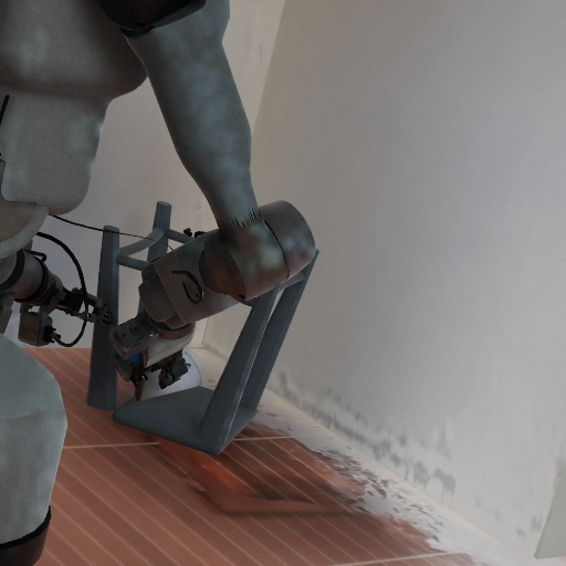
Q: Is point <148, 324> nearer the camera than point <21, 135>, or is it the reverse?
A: Point <21, 135>
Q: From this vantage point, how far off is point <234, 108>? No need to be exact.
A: 1.7 metres
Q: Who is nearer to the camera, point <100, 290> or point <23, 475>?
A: Point <23, 475>
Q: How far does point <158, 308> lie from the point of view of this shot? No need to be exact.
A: 2.1 metres
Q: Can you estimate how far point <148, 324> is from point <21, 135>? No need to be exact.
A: 0.5 metres
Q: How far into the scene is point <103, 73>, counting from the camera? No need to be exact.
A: 1.8 metres
